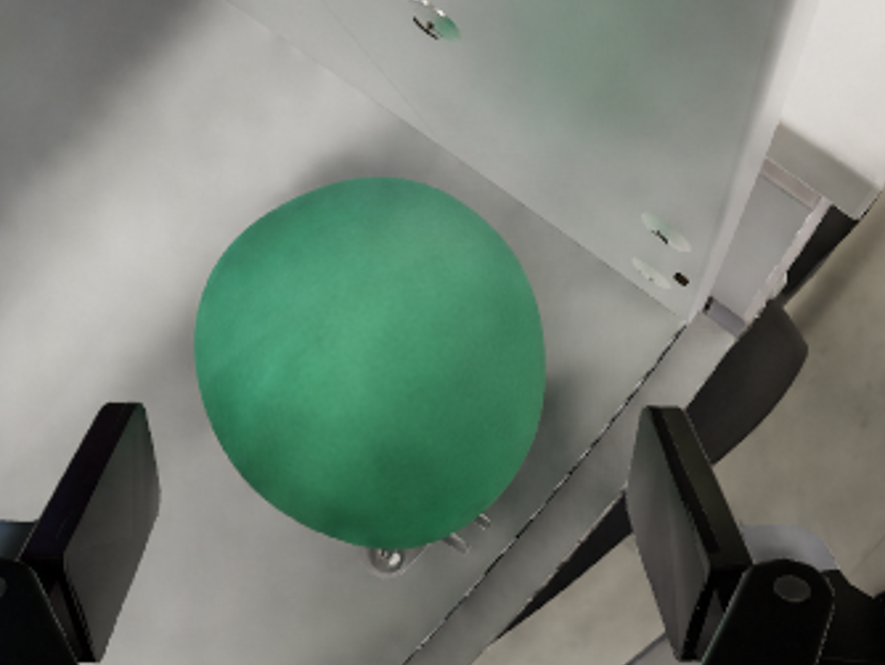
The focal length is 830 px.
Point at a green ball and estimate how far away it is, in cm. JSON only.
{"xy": [388, 321], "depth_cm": 12.0}
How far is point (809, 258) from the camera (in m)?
0.498
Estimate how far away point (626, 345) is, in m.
0.165
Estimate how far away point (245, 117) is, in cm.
20.4
